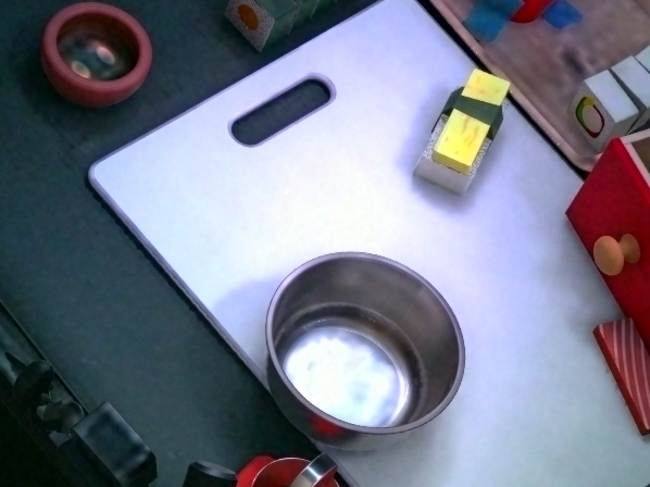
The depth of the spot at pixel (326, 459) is 1.37 metres.
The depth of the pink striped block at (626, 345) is 1.54 metres.
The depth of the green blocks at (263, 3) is 1.58 metres.
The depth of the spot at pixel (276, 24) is 1.58 metres.
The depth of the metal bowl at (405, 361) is 1.50 metres.
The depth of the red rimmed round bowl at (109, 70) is 1.55 metres.
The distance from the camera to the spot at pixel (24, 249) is 1.49 metres.
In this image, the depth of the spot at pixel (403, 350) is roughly 1.50 metres.
